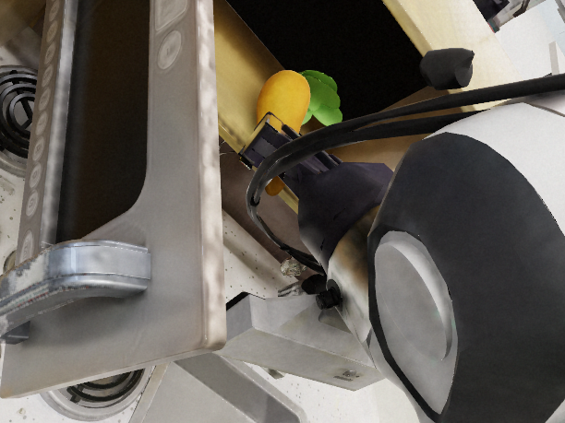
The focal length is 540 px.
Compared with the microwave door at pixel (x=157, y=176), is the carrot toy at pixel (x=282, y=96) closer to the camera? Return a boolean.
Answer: False
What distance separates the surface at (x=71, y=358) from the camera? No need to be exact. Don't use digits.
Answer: Twenty-one centimetres
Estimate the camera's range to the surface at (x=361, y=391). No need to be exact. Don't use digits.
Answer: Eighty-six centimetres
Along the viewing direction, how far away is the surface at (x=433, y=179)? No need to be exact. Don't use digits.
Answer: Fifteen centimetres
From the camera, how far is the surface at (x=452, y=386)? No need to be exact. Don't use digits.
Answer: Fifteen centimetres
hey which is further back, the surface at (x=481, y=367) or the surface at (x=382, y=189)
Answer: The surface at (x=382, y=189)
